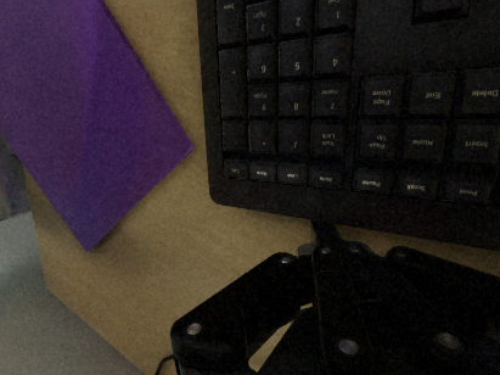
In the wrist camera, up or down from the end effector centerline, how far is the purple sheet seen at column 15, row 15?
up: 14.5 cm
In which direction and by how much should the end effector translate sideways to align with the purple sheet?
left: 25.2 cm
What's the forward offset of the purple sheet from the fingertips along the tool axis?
15.6 cm
